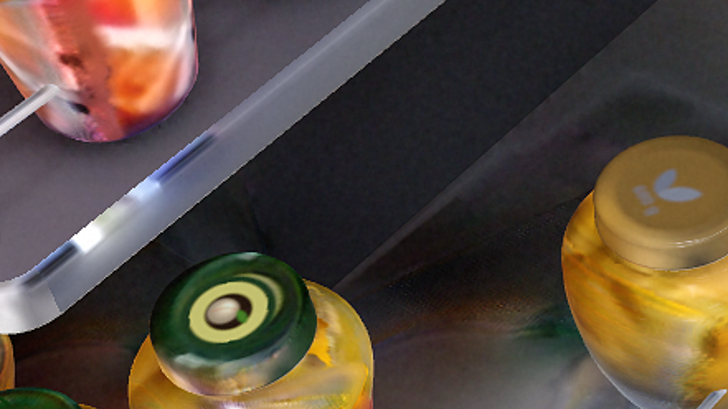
> Is the camera closer to the peach jar near column 689, row 246 than to the point at column 203, row 7?
No
> Guess how far the point at column 563, row 352 is from the lens. Write numbers in words.
One thousand sixty-five millimetres
> I'm trying to figure out if the point at column 88, row 142 or the point at column 179, row 404 is closer to the camera. Which?
The point at column 88, row 142
> Work out how far the point at column 471, row 99 is from the camera's viewpoint. Write numbers in words.
One thousand one hundred fifty-eight millimetres
> What is the direct line distance between the point at column 359, row 271 and the peach jar near column 689, row 246? Write numbers in words.
Two hundred seventy-nine millimetres
> Tell me how far into the scene the point at column 420, row 363 sits, measured from the camera. Write numbers in words.
One thousand seventy-nine millimetres
> How far into the scene is the point at column 359, row 271, counting from the camera? Write numbers in words.
One thousand one hundred forty-two millimetres
